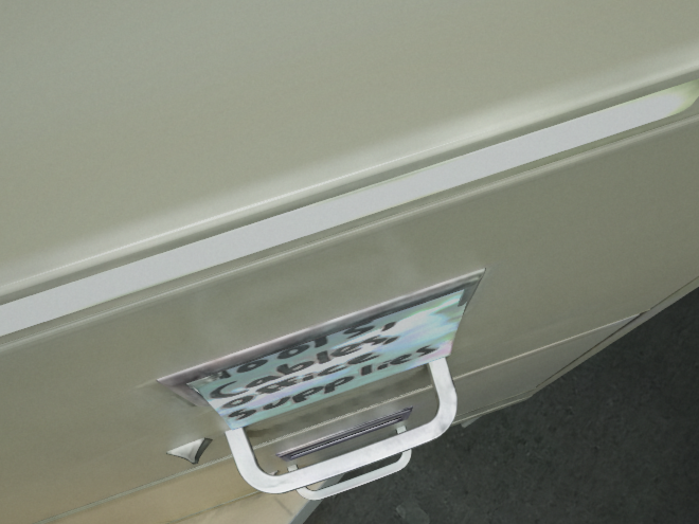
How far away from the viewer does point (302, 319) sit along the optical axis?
0.204 metres

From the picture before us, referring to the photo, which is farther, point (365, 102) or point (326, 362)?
point (326, 362)

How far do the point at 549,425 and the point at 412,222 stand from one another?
1668 millimetres

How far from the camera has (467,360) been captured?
0.399m

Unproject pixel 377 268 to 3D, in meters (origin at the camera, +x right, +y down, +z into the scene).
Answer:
(0.006, 0.001, 0.183)

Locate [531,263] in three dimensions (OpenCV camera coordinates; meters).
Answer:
(0.049, 0.000, 0.233)

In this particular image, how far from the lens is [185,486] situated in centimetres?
51.7

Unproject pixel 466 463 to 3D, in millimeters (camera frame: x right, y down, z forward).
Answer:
(233, 400, 1728)

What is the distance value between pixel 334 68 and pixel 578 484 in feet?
5.613

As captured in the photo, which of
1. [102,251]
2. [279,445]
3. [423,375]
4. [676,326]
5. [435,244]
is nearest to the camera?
[102,251]

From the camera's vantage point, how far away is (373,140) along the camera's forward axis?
0.130 metres

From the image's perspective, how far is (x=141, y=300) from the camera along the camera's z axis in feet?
0.494

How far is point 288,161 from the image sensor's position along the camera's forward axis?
0.423 feet

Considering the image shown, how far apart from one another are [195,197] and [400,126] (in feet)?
0.107

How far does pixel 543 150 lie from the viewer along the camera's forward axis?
0.476ft

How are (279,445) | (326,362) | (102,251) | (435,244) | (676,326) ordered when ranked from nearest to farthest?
1. (102,251)
2. (435,244)
3. (326,362)
4. (279,445)
5. (676,326)

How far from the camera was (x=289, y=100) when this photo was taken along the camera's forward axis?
5.19 inches

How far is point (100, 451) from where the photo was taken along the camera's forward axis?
288 mm

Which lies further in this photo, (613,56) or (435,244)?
(435,244)

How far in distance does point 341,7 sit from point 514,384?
538 mm

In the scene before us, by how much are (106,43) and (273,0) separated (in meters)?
0.027

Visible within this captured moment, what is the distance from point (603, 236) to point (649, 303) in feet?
0.710

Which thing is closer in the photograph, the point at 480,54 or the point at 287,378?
the point at 480,54
